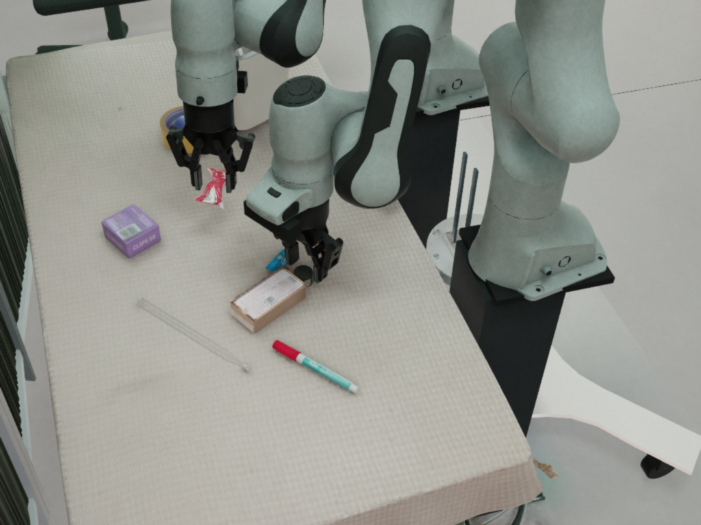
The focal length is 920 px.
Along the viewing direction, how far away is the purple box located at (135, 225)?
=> 4.9 ft
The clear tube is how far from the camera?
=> 4.5 ft
